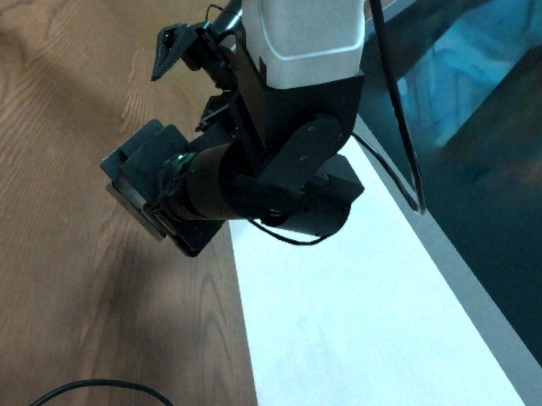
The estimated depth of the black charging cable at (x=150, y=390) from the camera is 30 cm.
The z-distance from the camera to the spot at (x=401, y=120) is 24 cm.
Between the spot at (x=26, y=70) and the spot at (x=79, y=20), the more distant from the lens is the spot at (x=79, y=20).
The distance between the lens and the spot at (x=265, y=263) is 86 cm.
